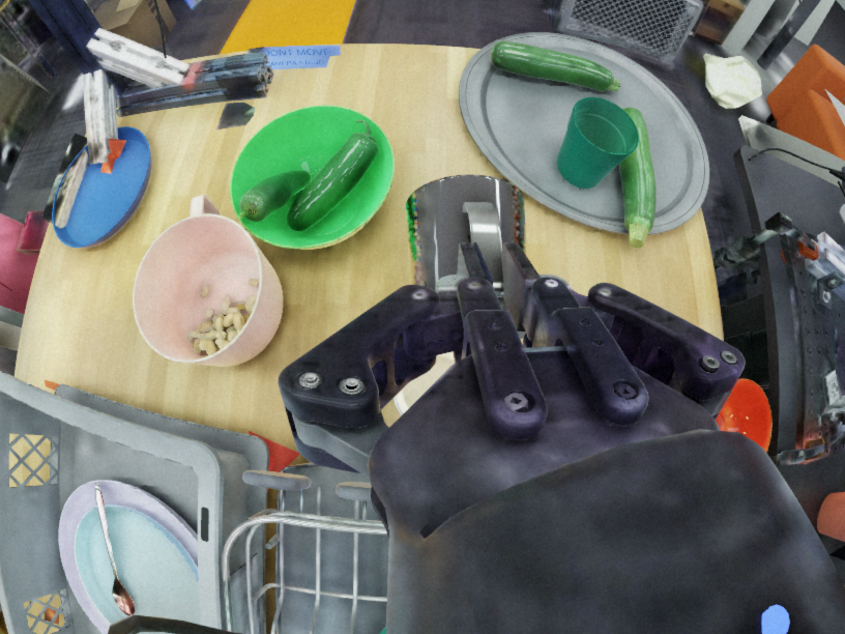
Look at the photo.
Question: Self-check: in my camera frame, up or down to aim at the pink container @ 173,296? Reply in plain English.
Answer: Head down to aim at the pink container @ 173,296.

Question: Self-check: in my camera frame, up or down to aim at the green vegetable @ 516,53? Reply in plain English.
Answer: Head up to aim at the green vegetable @ 516,53.

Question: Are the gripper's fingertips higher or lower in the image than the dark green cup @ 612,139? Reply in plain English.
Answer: In the image, the gripper's fingertips appear lower than the dark green cup @ 612,139.

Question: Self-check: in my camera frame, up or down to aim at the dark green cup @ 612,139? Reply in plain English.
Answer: Head up to aim at the dark green cup @ 612,139.

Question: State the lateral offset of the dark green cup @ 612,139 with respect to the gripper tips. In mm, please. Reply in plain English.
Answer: Best guess: 191mm to the right.

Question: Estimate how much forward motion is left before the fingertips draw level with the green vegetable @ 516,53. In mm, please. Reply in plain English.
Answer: Around 351mm to go.

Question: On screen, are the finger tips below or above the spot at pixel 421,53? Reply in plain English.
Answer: The finger tips appear below the spot at pixel 421,53 in the image.

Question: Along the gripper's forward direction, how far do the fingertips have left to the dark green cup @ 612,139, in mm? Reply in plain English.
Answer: Something like 251mm.

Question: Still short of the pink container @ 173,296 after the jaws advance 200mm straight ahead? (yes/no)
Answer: no

